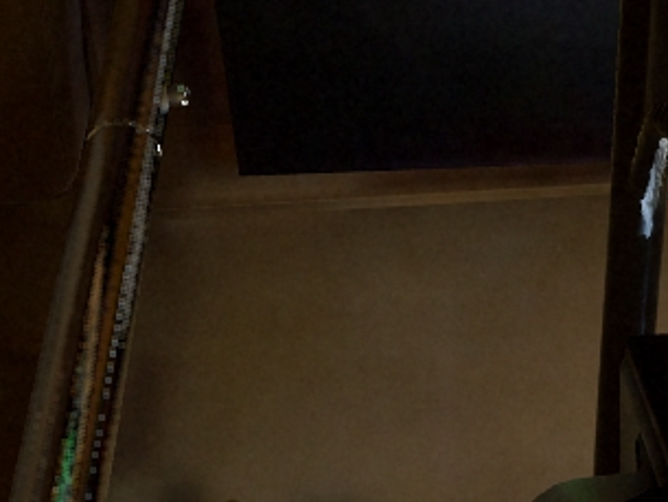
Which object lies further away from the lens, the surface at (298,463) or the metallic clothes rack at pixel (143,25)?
surface at (298,463)
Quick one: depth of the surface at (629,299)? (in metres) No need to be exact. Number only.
0.19
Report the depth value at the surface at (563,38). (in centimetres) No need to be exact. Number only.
129
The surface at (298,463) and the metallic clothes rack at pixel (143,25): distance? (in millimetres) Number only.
1134
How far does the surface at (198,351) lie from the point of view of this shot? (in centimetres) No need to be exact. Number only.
180
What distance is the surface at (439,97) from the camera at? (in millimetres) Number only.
1333
